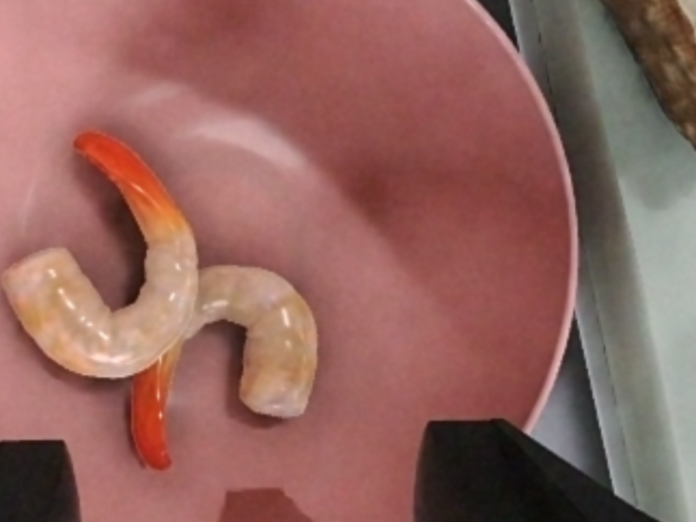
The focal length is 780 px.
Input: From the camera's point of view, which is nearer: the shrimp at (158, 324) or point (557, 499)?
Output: point (557, 499)
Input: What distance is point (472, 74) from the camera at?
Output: 15.7 cm
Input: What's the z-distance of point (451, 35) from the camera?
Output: 15.3 cm
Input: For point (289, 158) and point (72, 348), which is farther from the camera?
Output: point (289, 158)
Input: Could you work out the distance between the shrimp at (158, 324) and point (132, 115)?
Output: 4.9 cm
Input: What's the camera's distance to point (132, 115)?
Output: 17.7 cm
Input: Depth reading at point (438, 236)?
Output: 18.5 cm
